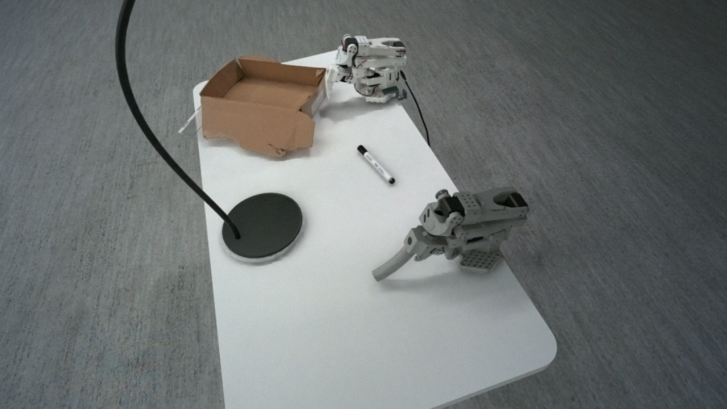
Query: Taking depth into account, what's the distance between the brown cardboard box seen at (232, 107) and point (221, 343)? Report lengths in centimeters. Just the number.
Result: 63.6
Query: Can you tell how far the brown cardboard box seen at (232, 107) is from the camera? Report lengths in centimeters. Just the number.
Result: 112.9
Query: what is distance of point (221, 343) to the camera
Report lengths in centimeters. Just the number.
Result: 76.1
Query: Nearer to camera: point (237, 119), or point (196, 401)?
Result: point (237, 119)
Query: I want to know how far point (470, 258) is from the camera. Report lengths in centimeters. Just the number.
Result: 80.8
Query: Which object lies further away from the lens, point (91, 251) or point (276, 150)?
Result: point (91, 251)
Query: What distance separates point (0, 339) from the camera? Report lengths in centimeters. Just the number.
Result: 162.8
